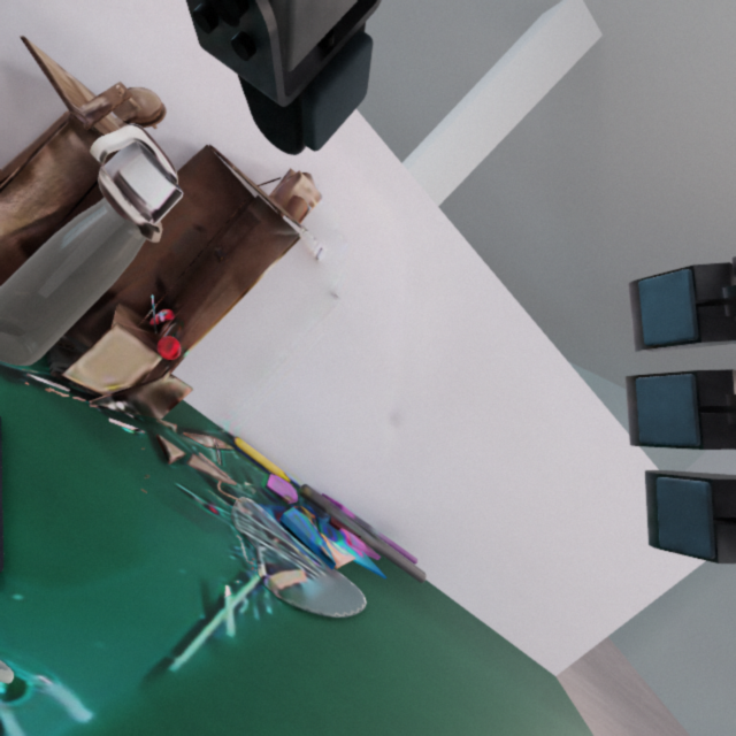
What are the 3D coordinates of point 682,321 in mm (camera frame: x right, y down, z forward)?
(98, -14, 149)

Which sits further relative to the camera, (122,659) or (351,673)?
(351,673)

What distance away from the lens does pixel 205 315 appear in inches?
21.37

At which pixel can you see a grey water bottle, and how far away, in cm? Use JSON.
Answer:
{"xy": [54, 282], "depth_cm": 43.2}

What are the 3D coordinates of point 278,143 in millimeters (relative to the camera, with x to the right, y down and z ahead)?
(-22, -54, 116)

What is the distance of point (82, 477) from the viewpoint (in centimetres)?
40.5

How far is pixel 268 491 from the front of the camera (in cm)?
65.8

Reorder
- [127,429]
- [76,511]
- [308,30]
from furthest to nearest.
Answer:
1. [127,429]
2. [76,511]
3. [308,30]

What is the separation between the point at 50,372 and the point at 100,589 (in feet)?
0.826

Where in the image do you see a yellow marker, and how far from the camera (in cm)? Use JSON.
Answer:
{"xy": [267, 462], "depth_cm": 70.9}

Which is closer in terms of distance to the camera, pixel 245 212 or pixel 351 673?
pixel 351 673

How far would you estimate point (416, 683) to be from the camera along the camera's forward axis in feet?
1.836

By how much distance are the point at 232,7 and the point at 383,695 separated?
1.881ft

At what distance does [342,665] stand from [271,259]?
1.400 ft

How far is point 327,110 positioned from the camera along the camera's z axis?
0.339ft

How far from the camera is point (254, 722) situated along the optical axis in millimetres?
344

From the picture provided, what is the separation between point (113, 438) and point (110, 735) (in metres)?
0.278

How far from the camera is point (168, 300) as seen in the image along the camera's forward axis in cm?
59.4

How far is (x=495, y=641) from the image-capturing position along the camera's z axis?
897mm
